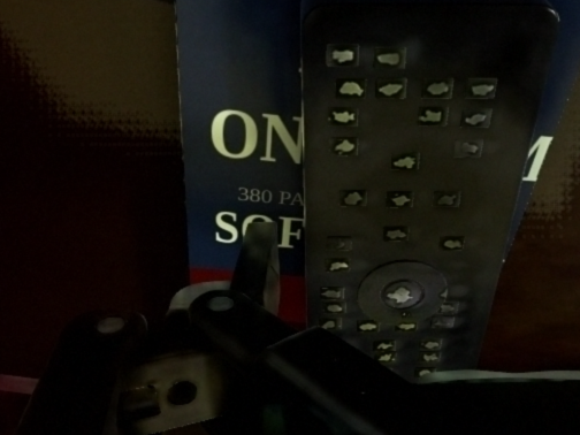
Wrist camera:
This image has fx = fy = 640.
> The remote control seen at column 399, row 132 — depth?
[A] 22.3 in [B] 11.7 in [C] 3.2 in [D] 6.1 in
D
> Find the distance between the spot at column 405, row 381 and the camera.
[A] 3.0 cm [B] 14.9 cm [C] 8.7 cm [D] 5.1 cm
C
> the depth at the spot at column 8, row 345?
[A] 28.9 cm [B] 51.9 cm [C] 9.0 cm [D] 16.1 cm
A
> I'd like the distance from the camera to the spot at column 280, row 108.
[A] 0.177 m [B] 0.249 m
A
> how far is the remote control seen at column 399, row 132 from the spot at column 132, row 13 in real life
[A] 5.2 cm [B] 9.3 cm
B
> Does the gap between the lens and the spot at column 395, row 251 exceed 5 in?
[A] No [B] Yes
B
